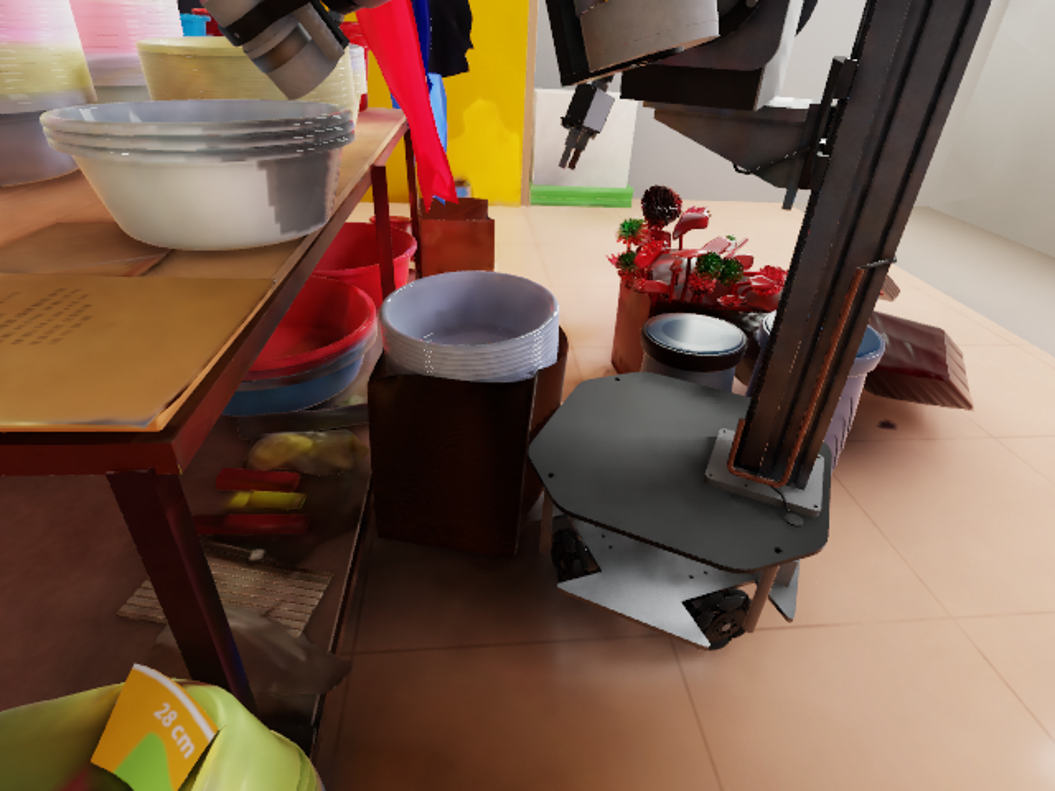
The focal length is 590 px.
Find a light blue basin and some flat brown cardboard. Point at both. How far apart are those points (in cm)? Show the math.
Light blue basin: pixel (462, 323), depth ≈ 137.3 cm
Flat brown cardboard: pixel (50, 345), depth ≈ 52.2 cm
Offset across the image ≈ 29.8 cm
Depth offset = 137.3 - 52.2 = 85.1 cm
Total distance = √(offset across the image² + depth offset²) = √(29.8² + 85.1²) = 90.2 cm
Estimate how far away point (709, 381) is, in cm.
138.1
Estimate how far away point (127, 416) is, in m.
0.437
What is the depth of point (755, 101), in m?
0.669
